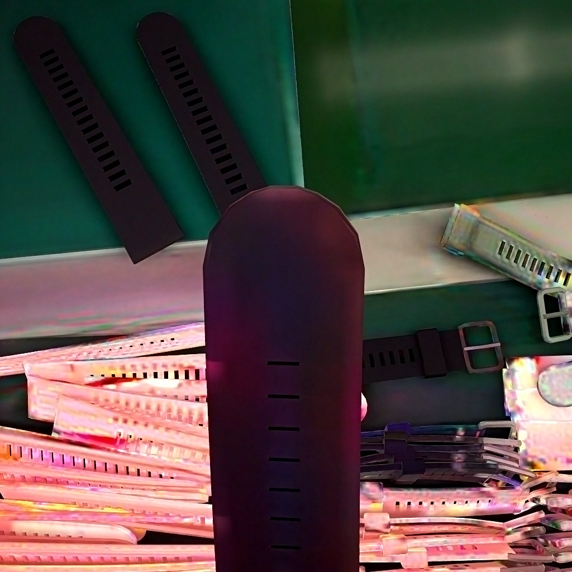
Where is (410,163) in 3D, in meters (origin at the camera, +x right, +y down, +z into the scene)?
(0.068, -0.067, 0.352)

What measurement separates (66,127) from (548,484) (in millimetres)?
248

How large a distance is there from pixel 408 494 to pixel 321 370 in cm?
20.7

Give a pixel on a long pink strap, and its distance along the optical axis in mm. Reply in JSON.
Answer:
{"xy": [91, 424], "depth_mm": 279}

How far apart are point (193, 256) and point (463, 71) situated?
21.6 cm

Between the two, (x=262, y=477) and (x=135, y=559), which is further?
(x=135, y=559)

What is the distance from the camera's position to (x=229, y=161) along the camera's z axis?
9.73 inches

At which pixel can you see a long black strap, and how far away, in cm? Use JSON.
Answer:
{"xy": [159, 33], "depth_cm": 27.0}

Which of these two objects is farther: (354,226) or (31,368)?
(354,226)

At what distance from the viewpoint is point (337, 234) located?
7.6 cm

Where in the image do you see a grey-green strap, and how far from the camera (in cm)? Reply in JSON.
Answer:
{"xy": [478, 237], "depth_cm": 31.3}

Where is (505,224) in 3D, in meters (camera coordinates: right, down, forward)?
(0.112, -0.032, 0.331)

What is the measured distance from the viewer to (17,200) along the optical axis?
24.6cm

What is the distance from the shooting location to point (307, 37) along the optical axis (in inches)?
14.97

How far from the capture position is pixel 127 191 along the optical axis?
0.795 feet

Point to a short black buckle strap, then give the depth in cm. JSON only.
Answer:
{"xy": [443, 345], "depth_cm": 31.0}

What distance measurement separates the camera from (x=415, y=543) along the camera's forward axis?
0.828 feet

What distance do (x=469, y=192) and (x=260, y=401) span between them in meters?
0.289

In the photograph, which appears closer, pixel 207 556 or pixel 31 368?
pixel 207 556

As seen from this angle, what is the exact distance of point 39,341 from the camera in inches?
12.26

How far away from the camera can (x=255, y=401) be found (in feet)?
0.274
